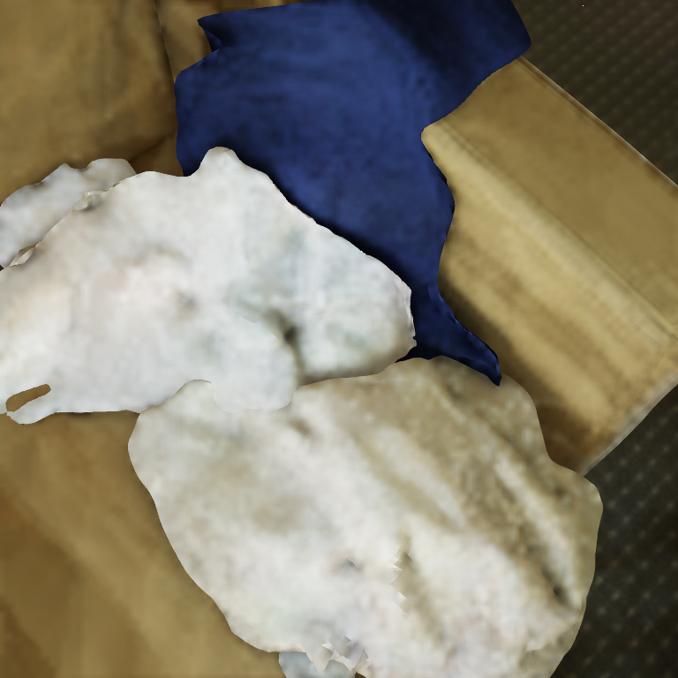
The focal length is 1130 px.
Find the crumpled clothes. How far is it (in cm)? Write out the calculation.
Position in the image: (378, 490)
Edges: (158, 516), (601, 516)
Size in the image = 601 - 158 = 443 px
Actual size ≈ 32.3 cm
Depth = focal length · actual size / size in the image = 1130 · 32.3 / 443 = 82.4 cm
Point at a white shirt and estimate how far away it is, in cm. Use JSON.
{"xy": [243, 296], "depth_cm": 80.9}
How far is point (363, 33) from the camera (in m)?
0.764
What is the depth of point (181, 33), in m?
0.954
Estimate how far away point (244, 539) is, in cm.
75.9
